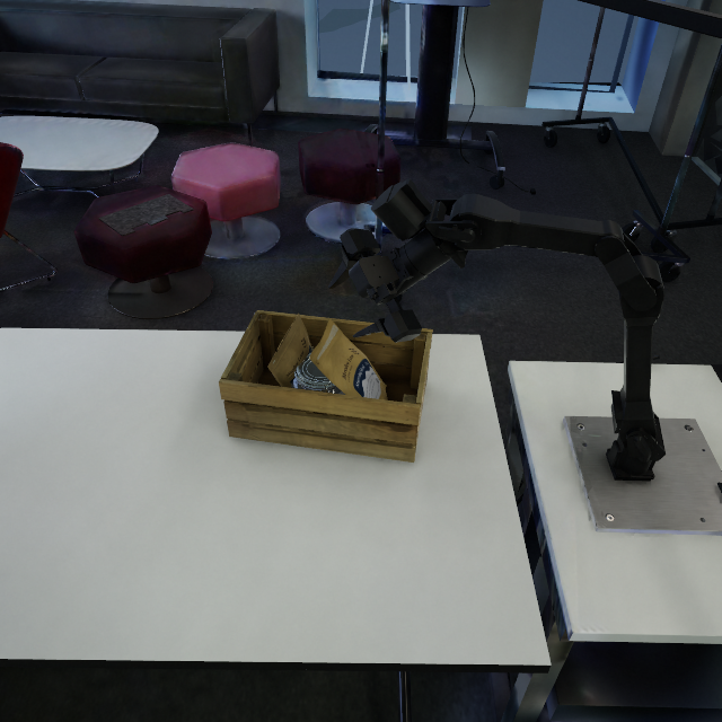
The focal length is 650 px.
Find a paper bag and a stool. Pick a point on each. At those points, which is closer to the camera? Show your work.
Paper bag: at (280, 366), depth ~ 118.0 cm
Stool: at (146, 255), depth ~ 248.3 cm
Compare the depths: 118.0 < 248.3
Closer: paper bag
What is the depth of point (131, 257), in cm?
245.9
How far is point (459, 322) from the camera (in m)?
2.723
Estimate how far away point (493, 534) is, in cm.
105.9
